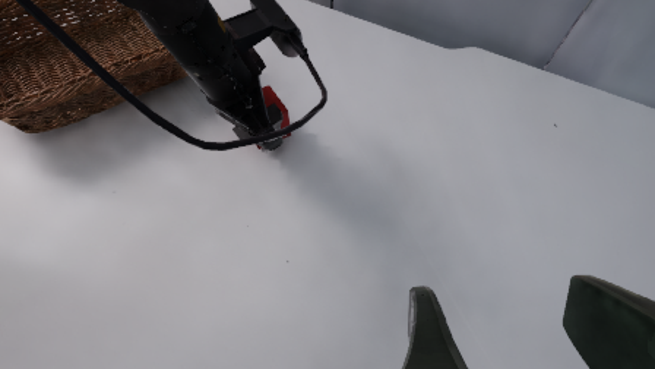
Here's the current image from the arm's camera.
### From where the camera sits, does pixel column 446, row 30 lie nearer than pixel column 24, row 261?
No

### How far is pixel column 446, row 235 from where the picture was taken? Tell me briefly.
About 440 millimeters.

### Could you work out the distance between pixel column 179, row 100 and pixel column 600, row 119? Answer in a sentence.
It's about 642 millimeters.

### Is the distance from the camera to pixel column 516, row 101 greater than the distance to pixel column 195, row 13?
Yes

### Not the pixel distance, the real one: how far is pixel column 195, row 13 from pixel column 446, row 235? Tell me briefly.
Close to 348 millimeters.

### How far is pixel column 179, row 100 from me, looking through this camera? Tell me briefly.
Somewhere near 548 millimeters.

